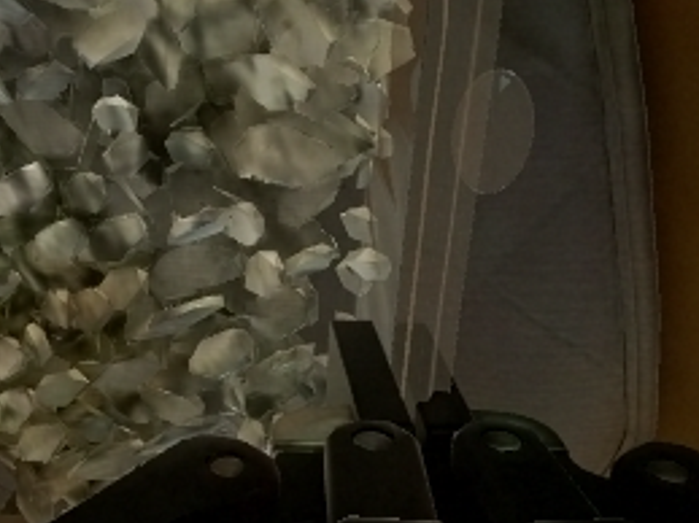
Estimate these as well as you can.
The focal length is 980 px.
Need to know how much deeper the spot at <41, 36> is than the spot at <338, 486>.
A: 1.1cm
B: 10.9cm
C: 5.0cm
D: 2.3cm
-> C
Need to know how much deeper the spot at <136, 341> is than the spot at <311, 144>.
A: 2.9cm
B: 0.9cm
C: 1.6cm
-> A
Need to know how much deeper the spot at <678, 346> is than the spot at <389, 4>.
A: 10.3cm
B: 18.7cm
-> A
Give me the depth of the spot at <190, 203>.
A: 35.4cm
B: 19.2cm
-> B
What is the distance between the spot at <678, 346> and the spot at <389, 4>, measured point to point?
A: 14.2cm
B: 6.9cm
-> A
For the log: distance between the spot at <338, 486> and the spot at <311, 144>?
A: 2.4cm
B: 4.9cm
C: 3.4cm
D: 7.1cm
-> D
